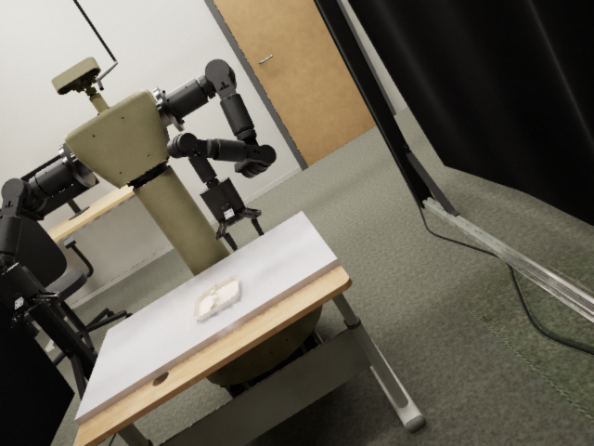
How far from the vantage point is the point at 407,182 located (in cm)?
267.2

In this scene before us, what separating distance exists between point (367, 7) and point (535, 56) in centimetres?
110.6

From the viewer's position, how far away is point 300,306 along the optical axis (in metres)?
1.27

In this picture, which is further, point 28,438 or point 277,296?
point 28,438

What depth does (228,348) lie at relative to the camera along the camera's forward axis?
127.4 cm

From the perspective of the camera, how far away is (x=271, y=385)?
1.46 meters

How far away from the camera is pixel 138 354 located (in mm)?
1476

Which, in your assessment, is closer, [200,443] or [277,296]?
[277,296]

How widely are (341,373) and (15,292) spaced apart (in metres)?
0.94

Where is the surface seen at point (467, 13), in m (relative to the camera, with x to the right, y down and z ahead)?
(0.503, -0.618, 1.505)

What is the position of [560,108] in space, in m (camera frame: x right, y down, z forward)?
(0.735, -0.320, 1.424)

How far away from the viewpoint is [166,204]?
5.731 feet

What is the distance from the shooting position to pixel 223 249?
1874 millimetres

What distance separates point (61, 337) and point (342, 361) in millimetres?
1758

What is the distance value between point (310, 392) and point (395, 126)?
1522mm

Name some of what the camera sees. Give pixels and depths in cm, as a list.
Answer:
- white tabletop (136, 363): 142.8 cm
- square tray (232, 289): 151.8 cm

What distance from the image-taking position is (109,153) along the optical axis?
165.0 cm

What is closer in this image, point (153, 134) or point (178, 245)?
point (153, 134)
